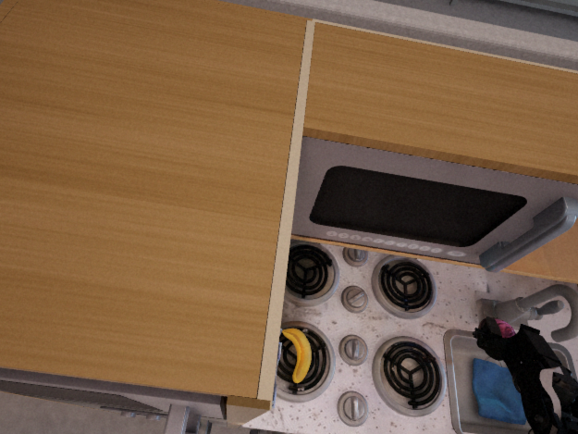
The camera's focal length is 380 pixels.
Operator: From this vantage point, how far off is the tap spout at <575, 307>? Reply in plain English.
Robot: The camera is 23.1 in from the tap spout at <575, 307>.
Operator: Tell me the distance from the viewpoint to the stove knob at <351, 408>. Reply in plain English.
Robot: Close to 24.9 in.
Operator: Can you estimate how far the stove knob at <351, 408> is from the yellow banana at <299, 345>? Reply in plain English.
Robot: 5.3 in or so.
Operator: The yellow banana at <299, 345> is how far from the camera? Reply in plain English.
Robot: Around 25.3 in.
